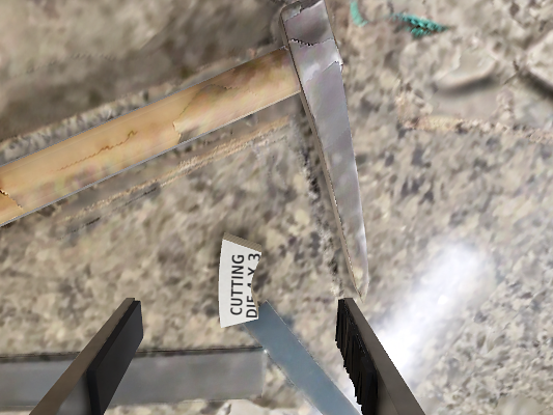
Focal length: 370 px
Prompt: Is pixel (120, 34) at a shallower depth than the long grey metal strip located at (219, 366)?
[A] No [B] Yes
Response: B

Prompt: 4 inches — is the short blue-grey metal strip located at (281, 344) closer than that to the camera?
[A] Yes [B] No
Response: B

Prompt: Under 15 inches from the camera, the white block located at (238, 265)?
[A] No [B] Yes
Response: B

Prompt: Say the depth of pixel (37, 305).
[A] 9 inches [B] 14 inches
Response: A

